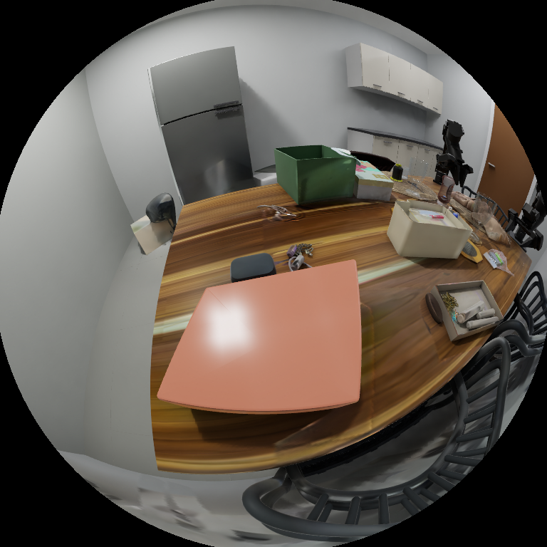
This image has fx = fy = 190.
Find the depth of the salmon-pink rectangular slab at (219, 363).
7.4 in
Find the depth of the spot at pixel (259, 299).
9.6 in
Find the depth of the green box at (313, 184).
21.3 in
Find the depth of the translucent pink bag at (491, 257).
13.3 in
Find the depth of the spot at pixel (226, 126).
47.7 in
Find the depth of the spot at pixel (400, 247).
15.0 in
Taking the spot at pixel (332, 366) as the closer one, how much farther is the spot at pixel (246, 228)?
13.5 in
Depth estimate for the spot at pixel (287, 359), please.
7.3 in
